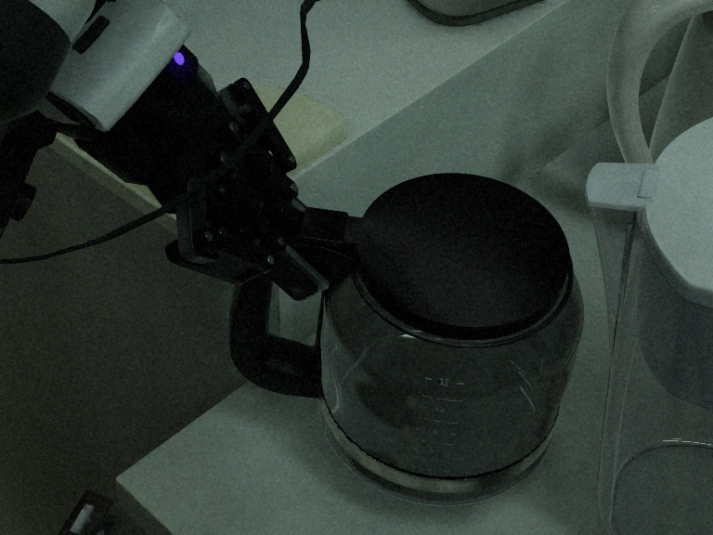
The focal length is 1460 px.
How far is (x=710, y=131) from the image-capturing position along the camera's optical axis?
2.450ft

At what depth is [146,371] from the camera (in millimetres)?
1075

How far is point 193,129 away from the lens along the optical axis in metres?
0.742

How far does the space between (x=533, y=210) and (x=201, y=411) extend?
332 millimetres

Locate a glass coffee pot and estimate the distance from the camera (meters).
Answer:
(407, 327), 0.784 meters

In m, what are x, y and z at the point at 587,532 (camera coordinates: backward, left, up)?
(-0.885, -0.140, -0.160)

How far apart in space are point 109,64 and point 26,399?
27.87 inches

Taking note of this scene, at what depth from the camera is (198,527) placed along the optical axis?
885 millimetres

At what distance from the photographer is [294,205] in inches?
32.47

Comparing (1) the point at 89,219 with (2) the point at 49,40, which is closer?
(2) the point at 49,40

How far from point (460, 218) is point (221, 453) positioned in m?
0.228

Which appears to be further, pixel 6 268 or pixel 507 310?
pixel 6 268

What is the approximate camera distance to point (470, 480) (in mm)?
847

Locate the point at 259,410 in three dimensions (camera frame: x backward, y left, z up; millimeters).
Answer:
(-947, 63, -92)

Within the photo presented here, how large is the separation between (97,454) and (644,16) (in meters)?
0.614

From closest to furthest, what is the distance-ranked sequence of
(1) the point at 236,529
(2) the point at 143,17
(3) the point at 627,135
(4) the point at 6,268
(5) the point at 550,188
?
(2) the point at 143,17, (1) the point at 236,529, (3) the point at 627,135, (5) the point at 550,188, (4) the point at 6,268

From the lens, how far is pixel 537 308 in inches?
30.72

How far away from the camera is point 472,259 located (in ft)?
2.623
